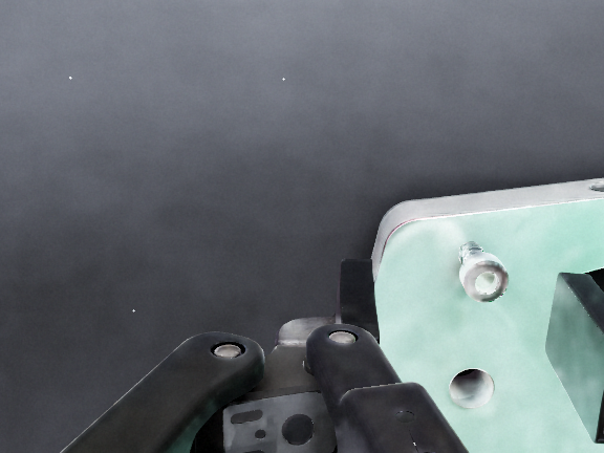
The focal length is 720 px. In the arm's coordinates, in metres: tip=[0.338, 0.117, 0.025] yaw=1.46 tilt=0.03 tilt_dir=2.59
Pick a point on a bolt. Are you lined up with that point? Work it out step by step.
Bolt: pixel (484, 272)
Where the gripper would land: (431, 241)
Error right in the image ≈ 0.011 m
Error up in the image ≈ 0.000 m
Image right, in the arm's axes = (cos(yaw), sin(yaw)) = (cos(1.46), sin(1.46)) = (0.111, 0.994)
Image up, in the arm's axes = (-sin(yaw), cos(yaw)) = (-0.994, 0.111)
Move = error right × image right + error up × image up = 0.011 × (0.111, 0.994) + 0.000 × (-0.994, 0.111) = (0.001, 0.011) m
New position = tip + move = (0.338, 0.117) + (0.001, 0.011) = (0.339, 0.128) m
Length of the move = √(0.001² + 0.011²) = 0.011 m
Lined up (within 0.02 m)? 0.011 < 0.02, so yes
